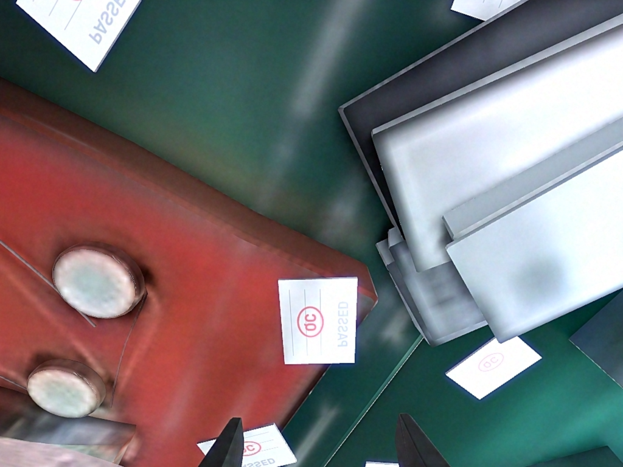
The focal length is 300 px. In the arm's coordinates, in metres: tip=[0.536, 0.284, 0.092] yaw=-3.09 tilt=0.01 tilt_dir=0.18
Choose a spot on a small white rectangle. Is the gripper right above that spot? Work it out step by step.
Small white rectangle: at (502, 362)
Where the gripper would land: (317, 341)
Gap right in the picture ≈ 0.111 m
Gap up in the picture ≈ -0.044 m
Picture right, in the arm's axes = (cos(yaw), sin(yaw)) = (cos(-3.09), sin(-3.09)) = (-0.999, -0.052)
Picture up, in the arm's axes = (-sin(yaw), cos(yaw)) = (0.052, -0.999)
Move = gap right * picture right + gap up * picture up = 0.111 * (-0.999, -0.052) + (-0.044) * (0.052, -0.999) = (-0.113, 0.038) m
New position = tip + move = (0.536, 0.284) + (-0.113, 0.038) = (0.423, 0.322) m
Length of the move = sqrt((-0.113)^2 + 0.038^2) = 0.119 m
Lined up (within 0.02 m)? 0.119 >= 0.02, so no
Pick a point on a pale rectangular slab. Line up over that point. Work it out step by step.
Pale rectangular slab: at (558, 268)
Where the gripper would land: (317, 341)
Gap right in the picture ≈ 0.090 m
Gap up in the picture ≈ 0.042 m
Picture right, in the arm's axes = (cos(yaw), sin(yaw)) = (cos(-3.09), sin(-3.09)) = (-0.999, -0.052)
Picture up, in the arm's axes = (-sin(yaw), cos(yaw)) = (0.052, -0.999)
Move = gap right * picture right + gap up * picture up = 0.090 * (-0.999, -0.052) + 0.042 * (0.052, -0.999) = (-0.088, -0.047) m
New position = tip + move = (0.536, 0.284) + (-0.088, -0.047) = (0.448, 0.237) m
Length of the move = sqrt((-0.088)^2 + (-0.047)^2) = 0.100 m
Lined up before moving (within 0.02 m)? 0.100 >= 0.02, so no
